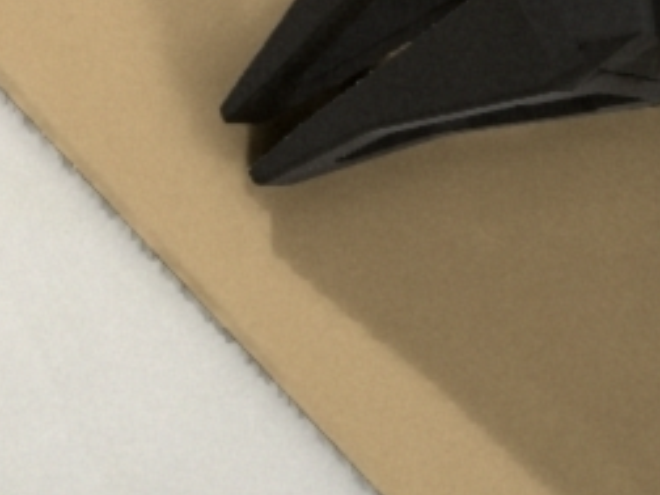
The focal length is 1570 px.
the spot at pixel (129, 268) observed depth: 30.6 cm
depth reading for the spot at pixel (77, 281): 30.5 cm
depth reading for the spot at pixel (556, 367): 30.2 cm
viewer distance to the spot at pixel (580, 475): 29.8 cm
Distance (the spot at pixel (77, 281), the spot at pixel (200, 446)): 4.0 cm
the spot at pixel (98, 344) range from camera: 30.2 cm
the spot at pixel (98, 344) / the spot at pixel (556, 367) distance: 8.7 cm
